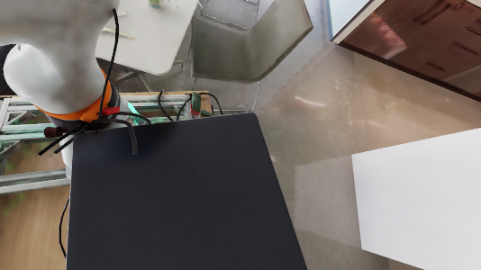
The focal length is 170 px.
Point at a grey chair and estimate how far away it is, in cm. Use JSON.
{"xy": [269, 41], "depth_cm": 104.6}
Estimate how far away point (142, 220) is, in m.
0.271
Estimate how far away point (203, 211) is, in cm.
29.6
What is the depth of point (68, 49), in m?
0.196
